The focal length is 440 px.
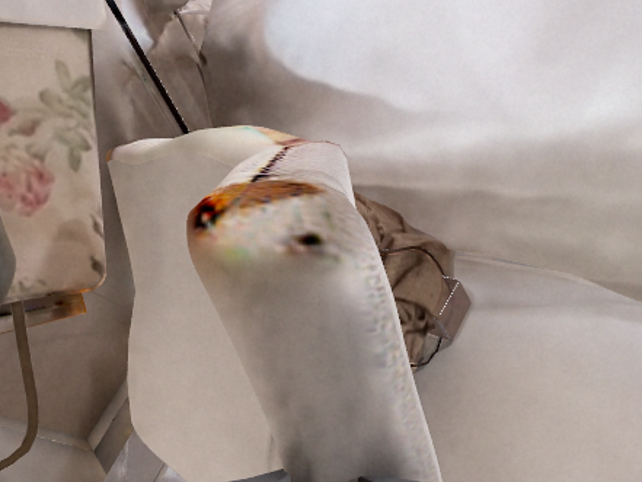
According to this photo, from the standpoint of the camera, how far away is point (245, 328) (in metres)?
0.07

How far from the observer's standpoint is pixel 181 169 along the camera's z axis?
192mm

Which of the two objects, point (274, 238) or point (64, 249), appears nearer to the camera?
point (274, 238)

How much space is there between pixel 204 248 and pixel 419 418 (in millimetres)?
49

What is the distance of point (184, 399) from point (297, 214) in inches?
7.65

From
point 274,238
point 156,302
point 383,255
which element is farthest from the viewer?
point 383,255

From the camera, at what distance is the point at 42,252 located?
0.39 m

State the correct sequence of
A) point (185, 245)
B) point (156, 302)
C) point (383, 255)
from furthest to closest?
point (383, 255) > point (156, 302) > point (185, 245)

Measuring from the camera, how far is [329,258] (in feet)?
0.21

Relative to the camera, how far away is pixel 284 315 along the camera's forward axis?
0.07 meters

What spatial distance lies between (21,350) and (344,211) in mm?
450

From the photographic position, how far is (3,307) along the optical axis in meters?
0.39

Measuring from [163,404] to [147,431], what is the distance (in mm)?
46

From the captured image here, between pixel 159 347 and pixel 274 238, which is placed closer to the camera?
pixel 274 238

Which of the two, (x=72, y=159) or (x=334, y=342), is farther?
(x=72, y=159)

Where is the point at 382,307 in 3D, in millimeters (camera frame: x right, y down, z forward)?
(9, 10, 69)

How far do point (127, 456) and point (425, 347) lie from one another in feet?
1.69

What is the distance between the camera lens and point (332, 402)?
3.06 inches

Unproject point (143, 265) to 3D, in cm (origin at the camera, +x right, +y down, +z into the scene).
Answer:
(-10.4, 1.5, 25.3)

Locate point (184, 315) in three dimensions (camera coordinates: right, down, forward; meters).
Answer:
(-0.069, 0.037, 0.218)

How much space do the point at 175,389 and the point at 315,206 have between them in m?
0.20

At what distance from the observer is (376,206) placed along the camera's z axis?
82.2 centimetres

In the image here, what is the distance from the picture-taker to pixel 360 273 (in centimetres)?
6.5
